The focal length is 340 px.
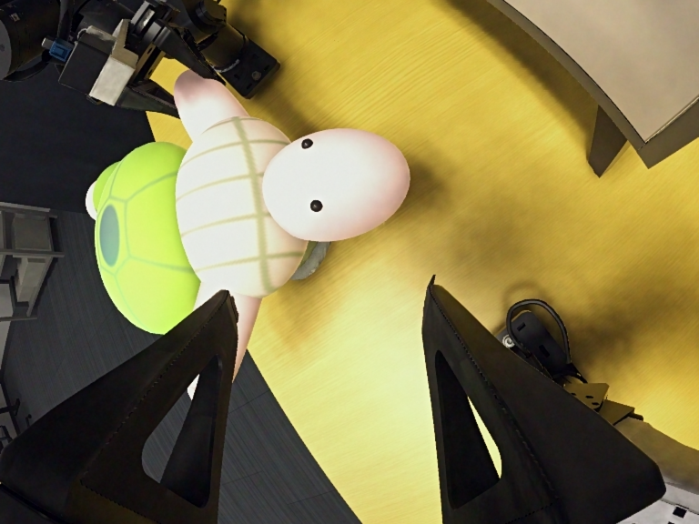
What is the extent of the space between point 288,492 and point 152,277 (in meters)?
1.443

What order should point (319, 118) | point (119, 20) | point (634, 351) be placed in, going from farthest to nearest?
point (319, 118) > point (634, 351) > point (119, 20)

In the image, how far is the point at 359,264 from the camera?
0.363 metres

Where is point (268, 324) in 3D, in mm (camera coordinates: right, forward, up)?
(-100, 400, -76)

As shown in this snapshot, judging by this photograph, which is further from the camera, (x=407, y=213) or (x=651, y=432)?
(x=407, y=213)

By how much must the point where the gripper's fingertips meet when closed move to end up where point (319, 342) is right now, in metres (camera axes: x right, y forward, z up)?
(-0.027, 0.278, -0.080)

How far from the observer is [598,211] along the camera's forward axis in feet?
0.914

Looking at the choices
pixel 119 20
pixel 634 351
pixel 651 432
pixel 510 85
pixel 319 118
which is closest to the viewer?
pixel 651 432

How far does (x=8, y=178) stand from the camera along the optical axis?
99.3 cm

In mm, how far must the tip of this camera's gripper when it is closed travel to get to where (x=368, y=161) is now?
96

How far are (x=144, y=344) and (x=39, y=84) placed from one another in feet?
4.506

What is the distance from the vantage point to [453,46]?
332 millimetres

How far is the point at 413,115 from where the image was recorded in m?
0.347

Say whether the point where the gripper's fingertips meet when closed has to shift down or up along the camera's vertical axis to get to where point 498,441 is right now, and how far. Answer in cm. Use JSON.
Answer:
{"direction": "down", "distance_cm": 1.7}

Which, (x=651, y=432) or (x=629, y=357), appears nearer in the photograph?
(x=651, y=432)

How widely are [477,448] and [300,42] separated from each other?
1.622 ft

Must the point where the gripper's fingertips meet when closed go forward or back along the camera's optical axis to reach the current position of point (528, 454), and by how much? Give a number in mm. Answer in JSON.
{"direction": "back", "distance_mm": 61}

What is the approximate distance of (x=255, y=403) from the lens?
1284 mm

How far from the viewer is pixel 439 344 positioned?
80mm

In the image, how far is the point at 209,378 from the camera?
84mm

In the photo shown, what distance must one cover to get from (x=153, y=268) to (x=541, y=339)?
1.087 feet

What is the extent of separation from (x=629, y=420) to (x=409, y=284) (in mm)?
244

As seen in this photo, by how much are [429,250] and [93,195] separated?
1.076ft

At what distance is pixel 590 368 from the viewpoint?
275mm

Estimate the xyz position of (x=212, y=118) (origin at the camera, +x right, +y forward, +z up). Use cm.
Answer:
(-10.0, 21.8, 10.5)

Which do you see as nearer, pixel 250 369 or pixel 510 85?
pixel 510 85

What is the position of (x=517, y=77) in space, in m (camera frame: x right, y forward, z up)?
(0.188, 0.307, 0.207)
